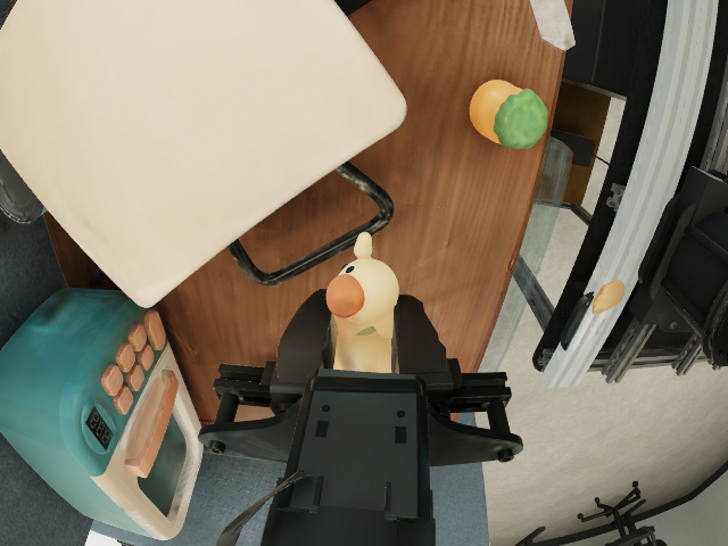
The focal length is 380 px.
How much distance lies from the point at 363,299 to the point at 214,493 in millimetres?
412

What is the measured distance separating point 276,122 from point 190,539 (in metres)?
0.476

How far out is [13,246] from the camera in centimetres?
20.3

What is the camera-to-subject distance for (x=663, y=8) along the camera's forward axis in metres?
0.168

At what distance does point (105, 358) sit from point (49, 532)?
0.222m

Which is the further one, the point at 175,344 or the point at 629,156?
the point at 175,344

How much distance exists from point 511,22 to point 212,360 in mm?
349

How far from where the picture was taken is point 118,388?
0.682 ft

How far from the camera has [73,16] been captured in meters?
0.084

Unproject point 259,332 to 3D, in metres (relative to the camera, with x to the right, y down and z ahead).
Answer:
(-0.086, 0.049, 0.298)

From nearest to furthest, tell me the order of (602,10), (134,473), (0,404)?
(0,404), (134,473), (602,10)

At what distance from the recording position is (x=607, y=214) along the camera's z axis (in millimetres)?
267

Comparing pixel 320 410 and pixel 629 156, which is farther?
pixel 629 156

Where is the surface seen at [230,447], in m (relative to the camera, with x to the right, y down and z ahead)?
(-0.041, 0.054, 0.103)

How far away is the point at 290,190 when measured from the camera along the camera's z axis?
128mm

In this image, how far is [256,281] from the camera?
222 millimetres

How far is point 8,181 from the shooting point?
0.164 metres
